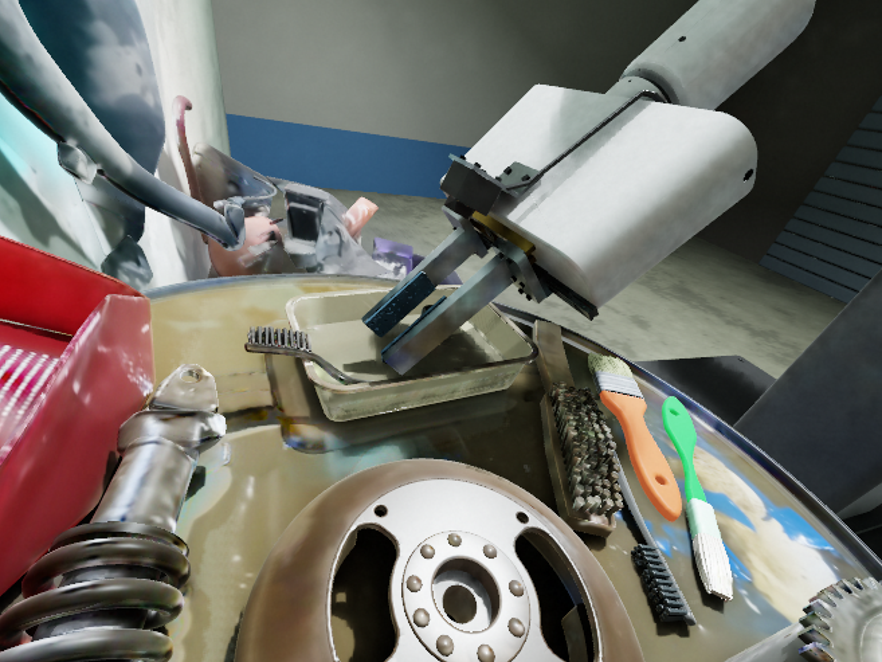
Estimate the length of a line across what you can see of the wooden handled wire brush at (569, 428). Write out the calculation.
Actual size ≈ 4.0 cm
Endpoints: (543, 433), (605, 422)
Size in pixels = sqrt((605 - 543)^2 + (433 - 422)^2) = 63 px
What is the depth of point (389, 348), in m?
0.24
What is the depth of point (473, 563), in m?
0.15
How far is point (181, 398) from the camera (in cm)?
19.4
